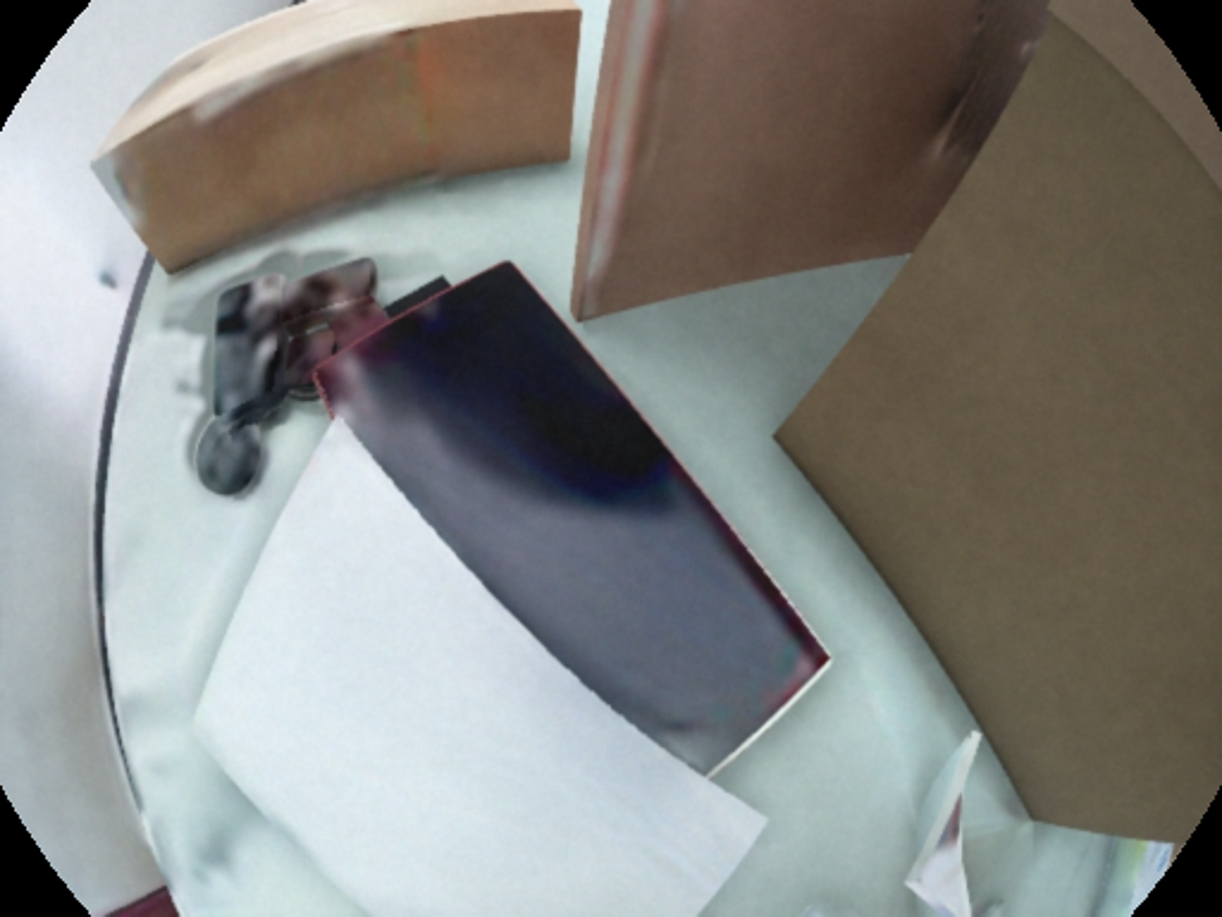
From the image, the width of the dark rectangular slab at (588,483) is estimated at 6 centimetres.
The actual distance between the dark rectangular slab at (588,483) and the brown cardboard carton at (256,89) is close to 18 centimetres.
